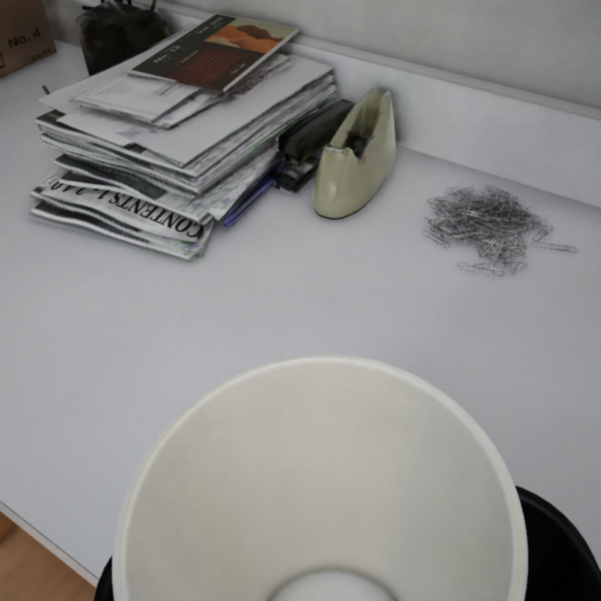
nearer the camera, the point at [247, 309] or the booklet at [242, 42]: The point at [247, 309]
camera-nearest of the point at [357, 363] and the tape dispenser at [353, 164]: The point at [357, 363]
closest to lens, the papers at [138, 96] or the point at [23, 478]: The point at [23, 478]
depth order the point at [207, 409] vs the point at [373, 293] - farther: The point at [373, 293]
